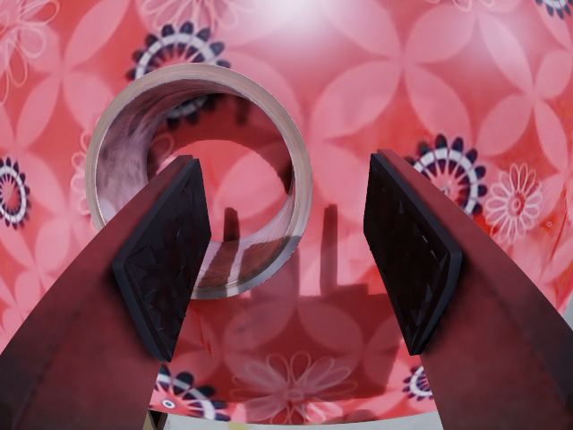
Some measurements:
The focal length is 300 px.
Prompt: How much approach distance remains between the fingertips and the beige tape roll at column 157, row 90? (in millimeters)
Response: Around 32 millimeters to go.

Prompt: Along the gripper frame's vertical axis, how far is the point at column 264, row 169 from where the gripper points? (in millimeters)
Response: The gripper should go 17 millimeters down.

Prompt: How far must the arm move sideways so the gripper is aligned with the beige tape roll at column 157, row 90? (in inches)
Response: Close to 1.8 inches to the left.

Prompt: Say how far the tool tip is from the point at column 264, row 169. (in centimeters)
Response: The gap is 6.8 centimeters.

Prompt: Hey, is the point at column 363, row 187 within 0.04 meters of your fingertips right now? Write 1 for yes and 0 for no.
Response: 0

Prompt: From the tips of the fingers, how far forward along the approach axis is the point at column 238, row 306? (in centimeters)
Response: Approximately 4.8 centimeters.

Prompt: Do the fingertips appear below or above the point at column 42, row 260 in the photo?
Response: The fingertips appear above the point at column 42, row 260 in the photo.

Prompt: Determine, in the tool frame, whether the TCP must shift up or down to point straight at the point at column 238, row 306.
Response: Shift down.

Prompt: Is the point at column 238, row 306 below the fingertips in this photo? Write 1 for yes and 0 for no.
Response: 1.

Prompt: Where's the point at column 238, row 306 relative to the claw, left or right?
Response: Left, judging by the image.

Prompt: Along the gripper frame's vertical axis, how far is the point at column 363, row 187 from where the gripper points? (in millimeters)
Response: You'd move 26 millimeters down.

